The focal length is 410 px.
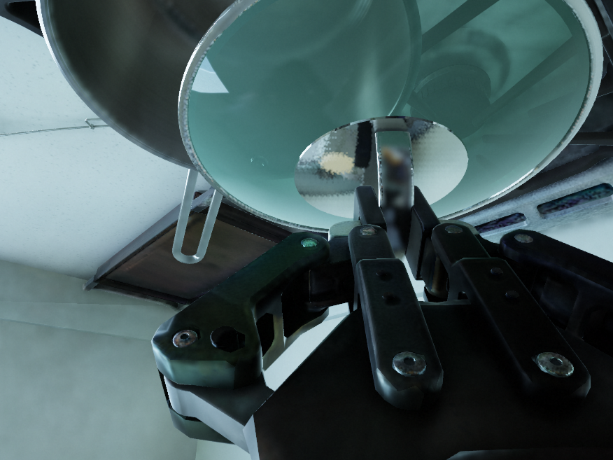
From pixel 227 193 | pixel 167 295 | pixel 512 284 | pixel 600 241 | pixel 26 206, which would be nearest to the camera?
pixel 512 284

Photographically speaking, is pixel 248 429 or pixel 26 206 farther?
pixel 26 206

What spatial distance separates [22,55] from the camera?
0.369m

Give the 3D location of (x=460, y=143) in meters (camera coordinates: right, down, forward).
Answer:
(0.060, -0.034, 0.159)

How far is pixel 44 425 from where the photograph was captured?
0.763 m

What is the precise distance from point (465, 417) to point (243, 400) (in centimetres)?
4.2

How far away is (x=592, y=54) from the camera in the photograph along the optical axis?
0.144 metres

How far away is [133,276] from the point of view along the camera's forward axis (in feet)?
2.605

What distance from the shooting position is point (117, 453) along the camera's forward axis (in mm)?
830

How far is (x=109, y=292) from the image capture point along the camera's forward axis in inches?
34.31

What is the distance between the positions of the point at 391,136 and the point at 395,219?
0.030 meters

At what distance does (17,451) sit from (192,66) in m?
0.882

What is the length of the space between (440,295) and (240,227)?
47.8cm

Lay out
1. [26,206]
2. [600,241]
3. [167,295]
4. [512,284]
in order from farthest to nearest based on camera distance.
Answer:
[167,295]
[26,206]
[600,241]
[512,284]

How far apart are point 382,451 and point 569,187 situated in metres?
0.481

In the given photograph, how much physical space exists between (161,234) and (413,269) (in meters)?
0.557

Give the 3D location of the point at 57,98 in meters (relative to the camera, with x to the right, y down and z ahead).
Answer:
(-0.254, -0.134, 0.414)

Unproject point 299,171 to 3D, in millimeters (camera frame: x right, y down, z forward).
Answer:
(-3, -25, 175)

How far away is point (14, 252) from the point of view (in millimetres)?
758

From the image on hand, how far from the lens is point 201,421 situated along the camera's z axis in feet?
0.292

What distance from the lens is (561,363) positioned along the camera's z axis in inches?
2.81

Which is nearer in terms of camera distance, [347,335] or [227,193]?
[347,335]
